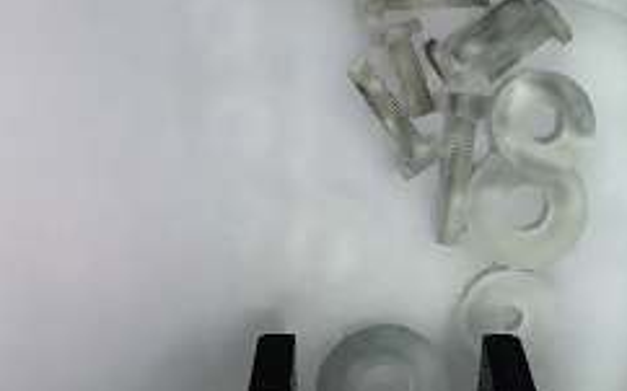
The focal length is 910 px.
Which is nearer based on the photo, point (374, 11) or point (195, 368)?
point (374, 11)

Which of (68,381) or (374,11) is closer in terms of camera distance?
(374,11)

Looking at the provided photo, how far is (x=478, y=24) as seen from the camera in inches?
7.14

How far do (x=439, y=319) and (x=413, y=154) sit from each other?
0.038 metres

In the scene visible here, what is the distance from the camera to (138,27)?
191mm

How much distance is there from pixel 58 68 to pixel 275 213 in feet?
0.179

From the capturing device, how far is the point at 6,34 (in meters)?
0.192

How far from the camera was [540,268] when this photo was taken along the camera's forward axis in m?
0.191

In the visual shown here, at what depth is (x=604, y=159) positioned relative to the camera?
0.627ft

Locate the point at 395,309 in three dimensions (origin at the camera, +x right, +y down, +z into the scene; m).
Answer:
(0.018, 0.025, 0.197)

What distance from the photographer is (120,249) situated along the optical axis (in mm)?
197

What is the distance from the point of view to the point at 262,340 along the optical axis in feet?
0.583

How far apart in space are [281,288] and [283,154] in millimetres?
29

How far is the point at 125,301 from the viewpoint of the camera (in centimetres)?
19.9

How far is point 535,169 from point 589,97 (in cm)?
2.1

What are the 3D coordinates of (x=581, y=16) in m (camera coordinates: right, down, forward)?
(0.056, -0.038, 0.187)
